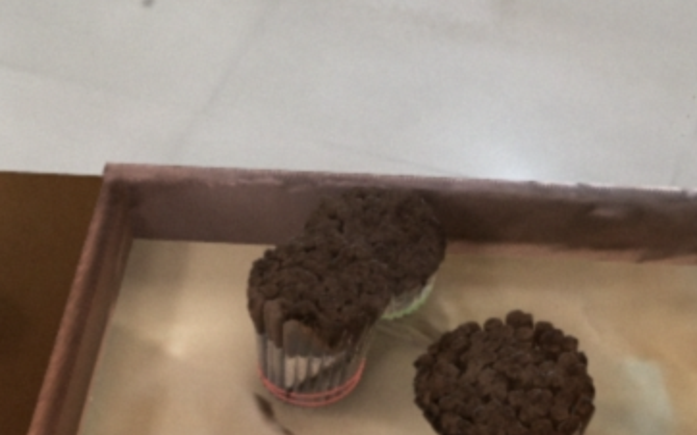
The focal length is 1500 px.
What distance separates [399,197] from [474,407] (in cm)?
13.8

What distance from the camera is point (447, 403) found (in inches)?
25.86

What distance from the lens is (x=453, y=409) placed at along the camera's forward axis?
0.657 meters

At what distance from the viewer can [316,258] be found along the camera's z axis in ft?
2.363

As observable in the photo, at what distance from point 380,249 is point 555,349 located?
10.4 centimetres

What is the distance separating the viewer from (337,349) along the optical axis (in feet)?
2.292

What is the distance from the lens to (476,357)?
0.676m

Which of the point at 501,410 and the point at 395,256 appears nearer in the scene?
the point at 501,410

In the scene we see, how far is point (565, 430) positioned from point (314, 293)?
0.136 m

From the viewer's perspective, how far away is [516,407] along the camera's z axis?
0.654 meters

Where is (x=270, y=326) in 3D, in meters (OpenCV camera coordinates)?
(-0.036, 0.051, 0.699)

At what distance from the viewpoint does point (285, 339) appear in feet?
2.271

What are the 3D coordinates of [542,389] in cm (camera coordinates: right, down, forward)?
(8.5, 7.6, 66.1)

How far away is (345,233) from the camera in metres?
0.736

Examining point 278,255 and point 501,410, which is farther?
point 278,255

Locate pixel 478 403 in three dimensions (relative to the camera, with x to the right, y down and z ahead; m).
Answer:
(0.057, 0.081, 0.655)

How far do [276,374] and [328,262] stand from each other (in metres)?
0.059

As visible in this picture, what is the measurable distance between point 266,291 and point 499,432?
133mm

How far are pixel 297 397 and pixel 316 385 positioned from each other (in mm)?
11

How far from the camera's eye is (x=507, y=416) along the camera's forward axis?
649mm
